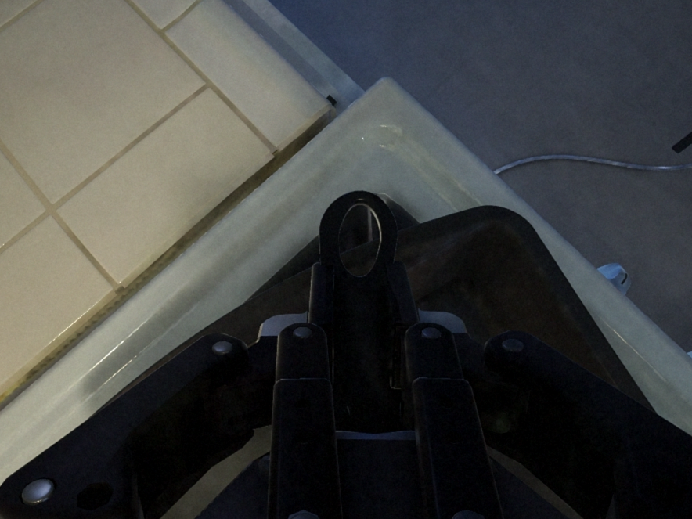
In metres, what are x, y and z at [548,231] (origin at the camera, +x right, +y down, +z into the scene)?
(0.104, -0.015, 0.301)

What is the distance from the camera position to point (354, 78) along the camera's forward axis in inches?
53.47

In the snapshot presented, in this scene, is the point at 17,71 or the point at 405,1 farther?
the point at 405,1

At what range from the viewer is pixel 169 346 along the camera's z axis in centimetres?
29.3

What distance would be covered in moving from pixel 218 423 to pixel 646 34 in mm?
1587

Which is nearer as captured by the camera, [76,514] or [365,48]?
[76,514]

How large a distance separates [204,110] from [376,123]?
0.317 ft

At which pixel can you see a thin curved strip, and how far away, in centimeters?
(669, 167), 128.2 centimeters

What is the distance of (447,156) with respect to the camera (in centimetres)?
31.0

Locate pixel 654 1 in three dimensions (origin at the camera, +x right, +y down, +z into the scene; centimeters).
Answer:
(75.3, -63.0, 142.9)

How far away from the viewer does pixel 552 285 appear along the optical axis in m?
0.224

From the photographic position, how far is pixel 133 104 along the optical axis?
1.058ft

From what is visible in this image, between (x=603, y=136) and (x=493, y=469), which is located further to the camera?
(x=603, y=136)

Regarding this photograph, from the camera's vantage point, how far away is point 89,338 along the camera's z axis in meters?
0.286

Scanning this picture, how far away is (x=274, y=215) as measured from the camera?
0.999 feet

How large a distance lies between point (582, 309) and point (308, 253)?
5.27 inches

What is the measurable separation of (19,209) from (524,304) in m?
0.261

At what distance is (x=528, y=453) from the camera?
5.35 inches
